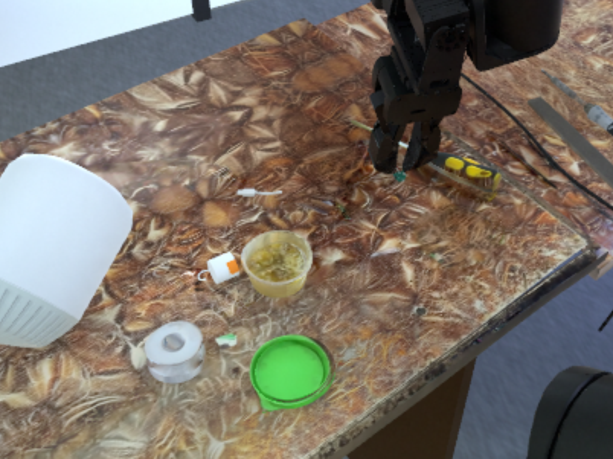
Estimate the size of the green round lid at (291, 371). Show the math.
Actual span ~ 8.0 cm
Edges: (250, 377), (335, 365)
Span in the image = sqrt((335 - 250)**2 + (377 - 365)**2) = 86 px
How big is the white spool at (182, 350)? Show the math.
Actual span ~ 5.9 cm
Edges: (146, 359), (204, 345)
Span in the image = sqrt((204 - 146)**2 + (359 - 345)**2) = 60 px
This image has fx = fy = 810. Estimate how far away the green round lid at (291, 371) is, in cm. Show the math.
Distance from the camera = focal length * actual span / span in the image = 810 * 8.0 / 86 = 75.3 cm
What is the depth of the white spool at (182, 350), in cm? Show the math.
Distance from the camera = focal length * actual span / span in the image = 810 * 5.9 / 60 = 79.7 cm
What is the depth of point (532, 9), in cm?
72.7
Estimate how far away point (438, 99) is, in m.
0.815
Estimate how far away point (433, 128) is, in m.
0.878
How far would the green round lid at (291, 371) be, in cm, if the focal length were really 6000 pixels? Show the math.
Distance from the camera = focal length * actual span / span in the image = 6000 * 8.0 / 86 = 558.1 cm
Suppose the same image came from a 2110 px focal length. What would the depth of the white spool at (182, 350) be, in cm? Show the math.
Distance from the camera = focal length * actual span / span in the image = 2110 * 5.9 / 60 = 207.5 cm
